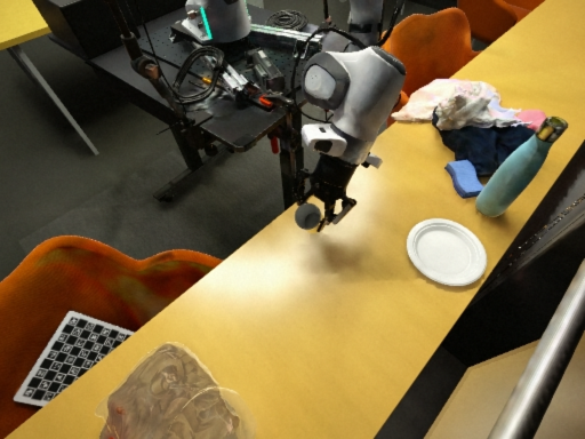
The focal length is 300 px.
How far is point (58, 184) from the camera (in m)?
1.915
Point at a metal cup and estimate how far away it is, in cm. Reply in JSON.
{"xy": [305, 221], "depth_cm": 72.4}
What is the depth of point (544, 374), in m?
0.409
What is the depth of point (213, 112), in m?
0.787
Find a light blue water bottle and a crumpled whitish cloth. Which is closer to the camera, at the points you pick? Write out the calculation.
Light blue water bottle: at (503, 192), depth ≈ 68.9 cm
Crumpled whitish cloth: at (459, 104), depth ≈ 84.7 cm
Compare the depths: 68.9 < 84.7
Closer to the camera: light blue water bottle
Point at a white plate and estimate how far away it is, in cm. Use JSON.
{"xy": [433, 242], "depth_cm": 72.9}
